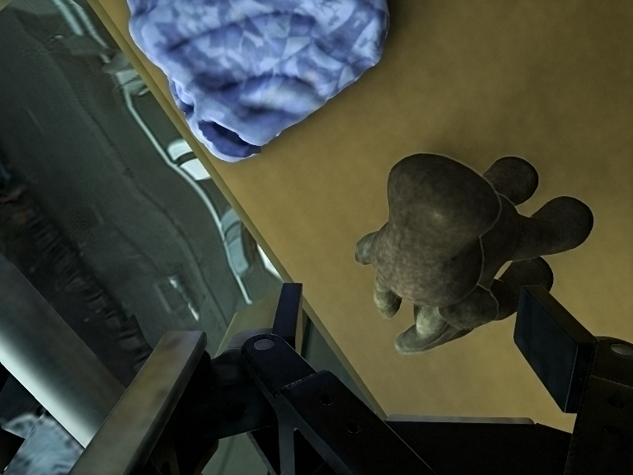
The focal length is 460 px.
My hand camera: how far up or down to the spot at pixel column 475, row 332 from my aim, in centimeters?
14.9 cm down
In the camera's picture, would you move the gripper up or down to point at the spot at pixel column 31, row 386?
down
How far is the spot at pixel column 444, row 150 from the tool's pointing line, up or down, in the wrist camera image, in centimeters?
2.3 cm up
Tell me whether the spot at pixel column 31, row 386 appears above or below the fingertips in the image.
below
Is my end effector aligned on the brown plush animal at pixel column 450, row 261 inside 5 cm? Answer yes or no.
yes
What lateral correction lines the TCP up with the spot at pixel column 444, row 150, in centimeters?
6.4 cm to the right
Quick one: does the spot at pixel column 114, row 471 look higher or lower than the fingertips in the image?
lower
